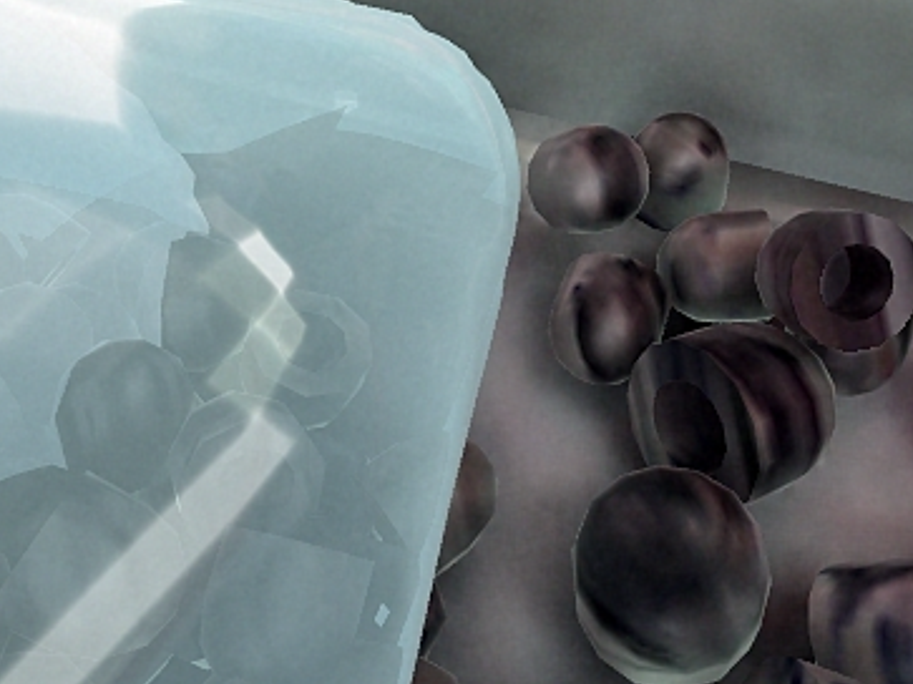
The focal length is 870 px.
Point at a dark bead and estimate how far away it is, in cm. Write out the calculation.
Position in the image: (695, 599)
Edge pixels: (576, 586), (769, 569)
Span in pixels = √((769 - 576)² + (586 - 569)²) = 194 px
Real span ≈ 1.7 cm
Depth = focal length × real span / span in pixels = 870 × 1.7 / 194 = 7.6 cm
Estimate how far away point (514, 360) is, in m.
0.107
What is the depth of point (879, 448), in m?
0.095
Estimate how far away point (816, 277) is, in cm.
8.1
